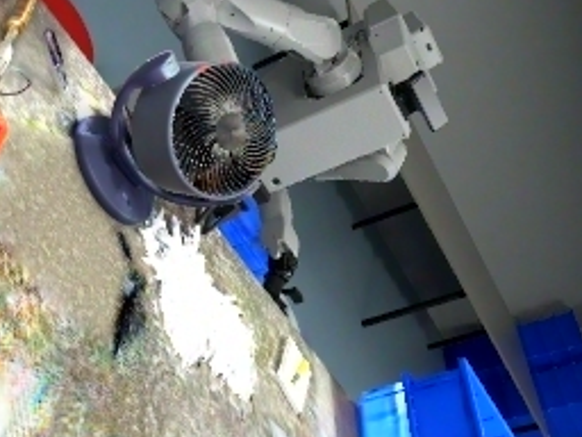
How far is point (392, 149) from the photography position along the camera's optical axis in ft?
7.113

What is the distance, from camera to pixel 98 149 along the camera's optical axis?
3.747ft

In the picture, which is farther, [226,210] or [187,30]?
[187,30]

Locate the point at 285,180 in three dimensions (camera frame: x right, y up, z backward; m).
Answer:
(-0.018, 0.106, -2.113)

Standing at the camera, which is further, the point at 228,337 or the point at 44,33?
the point at 228,337

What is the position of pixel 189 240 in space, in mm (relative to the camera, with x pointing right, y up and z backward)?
(-186, -40, -1362)

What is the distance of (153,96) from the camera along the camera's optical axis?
3.545ft

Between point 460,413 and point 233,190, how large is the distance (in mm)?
940

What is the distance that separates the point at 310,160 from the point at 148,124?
1.027 metres

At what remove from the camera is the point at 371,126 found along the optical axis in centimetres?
199.6

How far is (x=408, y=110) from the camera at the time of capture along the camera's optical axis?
1.986 metres

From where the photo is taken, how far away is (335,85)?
6.515 ft

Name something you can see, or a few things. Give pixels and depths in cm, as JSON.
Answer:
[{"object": "desk fan", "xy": [107, 151], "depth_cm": 115.8}]

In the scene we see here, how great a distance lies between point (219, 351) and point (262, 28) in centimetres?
87.1

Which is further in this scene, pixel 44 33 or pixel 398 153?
pixel 398 153

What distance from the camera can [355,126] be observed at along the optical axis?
6.547 ft

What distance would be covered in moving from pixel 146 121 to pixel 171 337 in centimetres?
35.7

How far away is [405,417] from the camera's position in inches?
73.92
